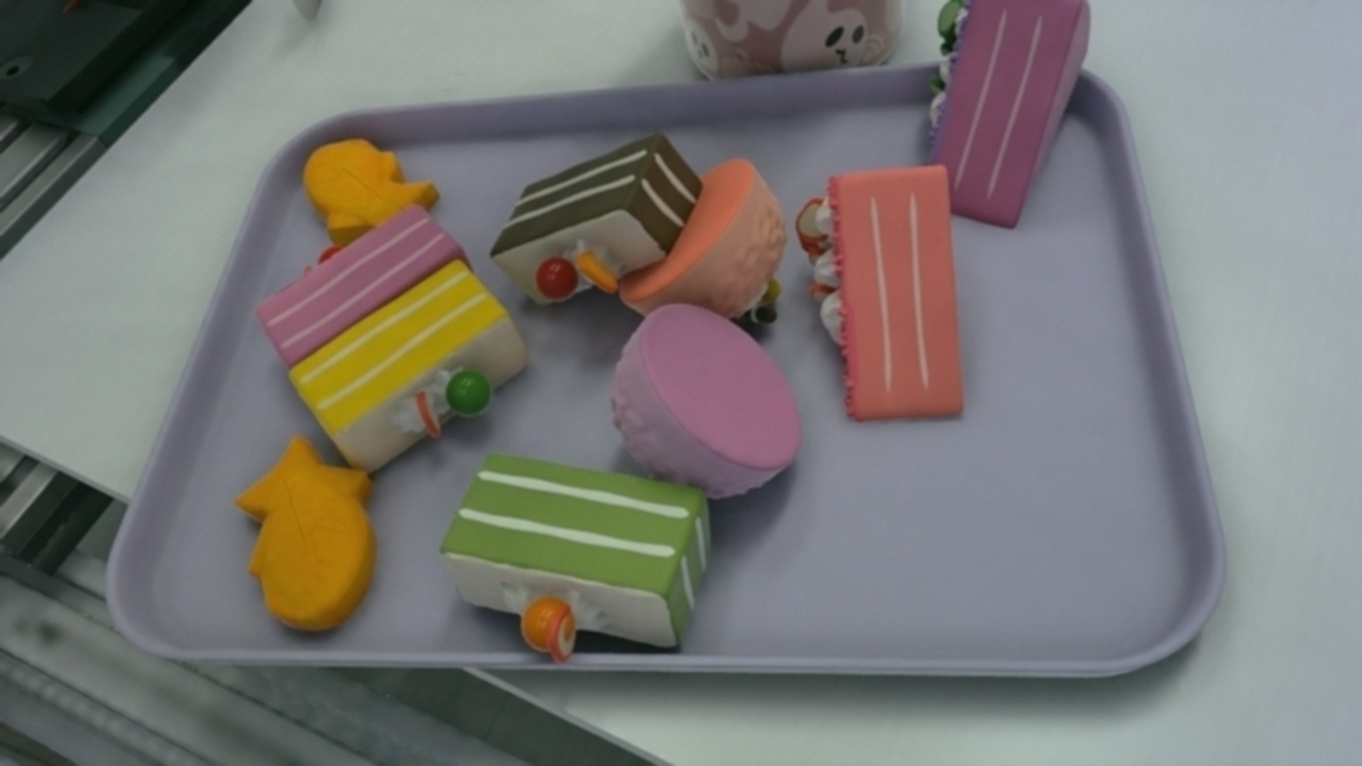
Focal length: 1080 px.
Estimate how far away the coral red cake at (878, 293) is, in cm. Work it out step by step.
Actual size: about 7.3 cm
Endpoints: (869, 170), (888, 418)
Apparent size = sqrt((888 - 869)^2 + (418 - 170)^2) = 249 px
Depth = focal length * actual size / apparent size = 1080 * 7.3 / 249 = 31.7 cm
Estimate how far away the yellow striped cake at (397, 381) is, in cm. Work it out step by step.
Actual size: about 6.4 cm
Endpoints: (324, 429), (506, 312)
Apparent size = sqrt((506 - 324)^2 + (429 - 312)^2) = 216 px
Depth = focal length * actual size / apparent size = 1080 * 6.4 / 216 = 32.0 cm
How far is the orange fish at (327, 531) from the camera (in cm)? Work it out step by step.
Actual size: about 3.3 cm
Endpoints: (259, 535), (374, 529)
Apparent size = sqrt((374 - 259)^2 + (535 - 529)^2) = 115 px
Depth = focal length * actual size / apparent size = 1080 * 3.3 / 115 = 31.0 cm
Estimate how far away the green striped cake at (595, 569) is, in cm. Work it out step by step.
Actual size: about 6.9 cm
Endpoints: (441, 541), (698, 588)
Apparent size = sqrt((698 - 441)^2 + (588 - 541)^2) = 261 px
Depth = focal length * actual size / apparent size = 1080 * 6.9 / 261 = 28.6 cm
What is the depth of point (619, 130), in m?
0.413
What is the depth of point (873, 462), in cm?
31.5
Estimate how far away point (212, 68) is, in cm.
48.5
